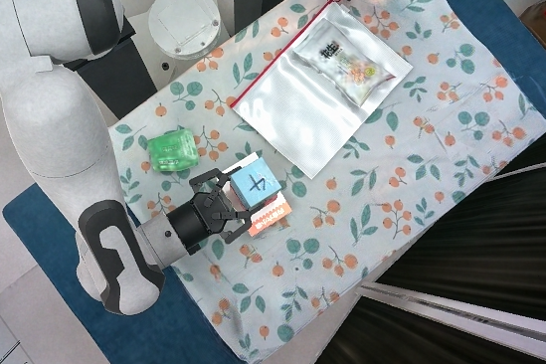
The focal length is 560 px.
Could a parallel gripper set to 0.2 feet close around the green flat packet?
No.
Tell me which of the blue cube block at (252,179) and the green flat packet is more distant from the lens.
The green flat packet.
